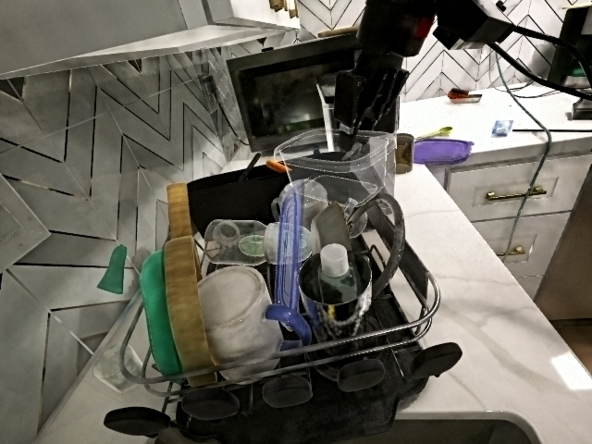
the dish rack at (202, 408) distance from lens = 21.6cm
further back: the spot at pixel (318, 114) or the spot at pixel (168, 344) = the spot at pixel (318, 114)
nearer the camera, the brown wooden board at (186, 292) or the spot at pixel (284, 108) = the brown wooden board at (186, 292)
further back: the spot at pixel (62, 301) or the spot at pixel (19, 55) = the spot at pixel (62, 301)
